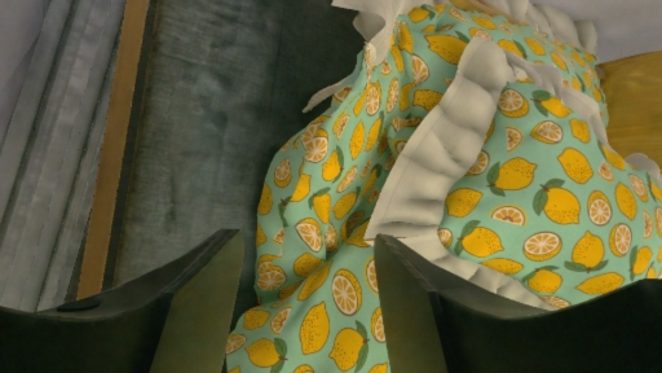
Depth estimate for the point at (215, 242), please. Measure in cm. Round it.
Around 12 cm.
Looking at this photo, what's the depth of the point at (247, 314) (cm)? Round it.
I'd say 24 cm.
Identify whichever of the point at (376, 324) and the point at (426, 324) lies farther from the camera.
The point at (376, 324) is deeper.
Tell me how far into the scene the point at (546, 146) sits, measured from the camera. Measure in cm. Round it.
23 cm from the camera.
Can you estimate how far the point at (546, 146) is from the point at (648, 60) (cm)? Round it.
Best guess: 30 cm.
